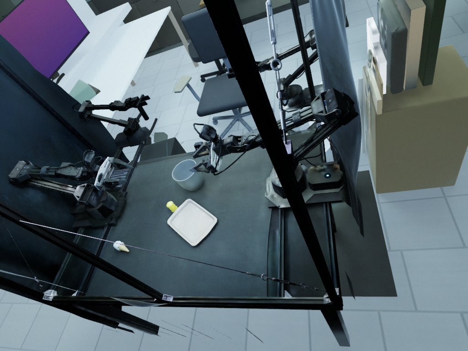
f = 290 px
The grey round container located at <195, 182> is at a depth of 4ft.
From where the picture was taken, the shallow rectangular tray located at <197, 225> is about 4ft away.
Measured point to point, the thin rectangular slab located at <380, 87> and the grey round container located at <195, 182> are 3ft apart.
